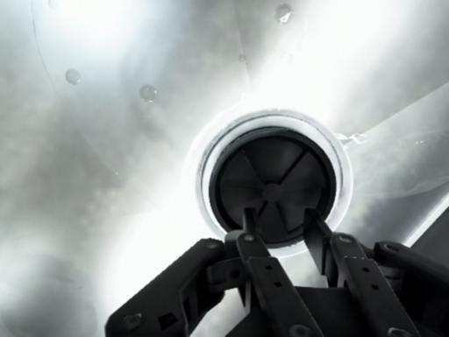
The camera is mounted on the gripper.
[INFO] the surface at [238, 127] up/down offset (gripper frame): 58 millimeters up
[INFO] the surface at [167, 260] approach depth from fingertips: 31 millimeters
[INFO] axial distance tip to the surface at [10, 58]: 25 millimeters
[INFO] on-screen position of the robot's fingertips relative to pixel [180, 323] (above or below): above
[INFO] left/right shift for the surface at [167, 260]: 84 millimeters left
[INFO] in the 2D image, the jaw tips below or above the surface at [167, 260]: above
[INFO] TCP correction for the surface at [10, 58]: 181 millimeters left, 105 millimeters up
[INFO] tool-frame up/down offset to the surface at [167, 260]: 51 millimeters down
